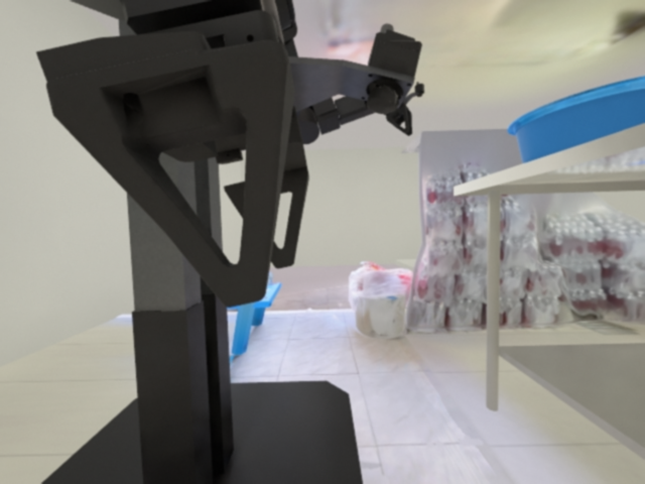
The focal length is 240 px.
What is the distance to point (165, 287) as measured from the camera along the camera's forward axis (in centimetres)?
35.3

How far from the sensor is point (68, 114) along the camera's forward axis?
0.07 meters

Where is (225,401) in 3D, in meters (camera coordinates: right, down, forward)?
(-0.192, 0.316, 0.477)

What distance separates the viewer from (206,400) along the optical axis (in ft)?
1.32

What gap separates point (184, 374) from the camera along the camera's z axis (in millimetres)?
357

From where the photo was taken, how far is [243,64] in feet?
0.21

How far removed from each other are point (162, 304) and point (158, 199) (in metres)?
0.35

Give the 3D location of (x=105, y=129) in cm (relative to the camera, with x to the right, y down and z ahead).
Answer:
(-6.1, -3.2, 6.8)

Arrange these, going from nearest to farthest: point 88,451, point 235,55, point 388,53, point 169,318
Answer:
1. point 235,55
2. point 388,53
3. point 169,318
4. point 88,451

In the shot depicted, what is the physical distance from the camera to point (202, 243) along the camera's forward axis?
81 millimetres

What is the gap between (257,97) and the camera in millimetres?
68

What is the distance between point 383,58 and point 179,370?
440 mm

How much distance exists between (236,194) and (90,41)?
4.99 inches

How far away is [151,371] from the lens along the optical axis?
1.171 feet

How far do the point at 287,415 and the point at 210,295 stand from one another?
389 mm

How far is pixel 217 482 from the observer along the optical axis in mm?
447

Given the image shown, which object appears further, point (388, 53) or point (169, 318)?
point (169, 318)

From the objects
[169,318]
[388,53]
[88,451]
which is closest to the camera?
[388,53]

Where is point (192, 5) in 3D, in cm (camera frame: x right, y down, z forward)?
(-5.3, -9.7, 9.9)

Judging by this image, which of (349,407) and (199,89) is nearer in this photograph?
(199,89)

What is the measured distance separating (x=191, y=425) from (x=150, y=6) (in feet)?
1.54

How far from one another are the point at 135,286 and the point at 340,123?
0.84 metres
